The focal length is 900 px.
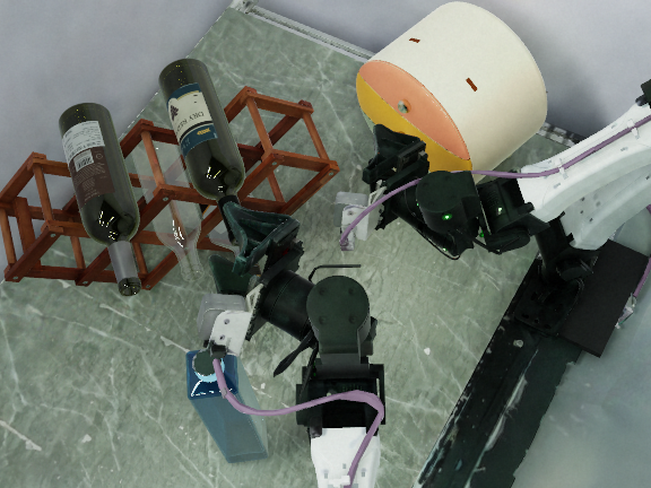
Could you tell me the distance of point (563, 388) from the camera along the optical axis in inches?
49.96

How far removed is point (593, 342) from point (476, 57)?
441mm

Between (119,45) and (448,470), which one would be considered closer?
(448,470)

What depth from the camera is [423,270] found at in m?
1.372

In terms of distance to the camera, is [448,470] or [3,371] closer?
[448,470]

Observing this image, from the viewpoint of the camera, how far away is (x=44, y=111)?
133.6cm

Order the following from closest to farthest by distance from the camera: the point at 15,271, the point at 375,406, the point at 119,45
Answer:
1. the point at 375,406
2. the point at 15,271
3. the point at 119,45

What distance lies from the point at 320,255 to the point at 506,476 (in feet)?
1.414

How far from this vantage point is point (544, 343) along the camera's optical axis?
1.301m

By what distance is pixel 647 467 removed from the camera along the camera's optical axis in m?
1.213

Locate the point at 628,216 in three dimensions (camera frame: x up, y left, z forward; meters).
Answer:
(0.036, -0.393, 1.158)

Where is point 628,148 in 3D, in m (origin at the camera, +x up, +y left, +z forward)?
(0.109, -0.346, 1.017)

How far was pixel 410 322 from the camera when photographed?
133.3 cm

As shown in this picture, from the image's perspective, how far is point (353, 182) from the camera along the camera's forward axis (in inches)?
57.32

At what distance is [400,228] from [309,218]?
0.147 metres

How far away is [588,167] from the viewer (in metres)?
1.045

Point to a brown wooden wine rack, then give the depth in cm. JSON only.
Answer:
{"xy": [74, 229], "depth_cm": 120.0}

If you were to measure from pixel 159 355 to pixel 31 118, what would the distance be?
15.62 inches

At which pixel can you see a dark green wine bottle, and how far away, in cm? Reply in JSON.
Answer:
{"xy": [111, 192], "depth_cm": 117.1}
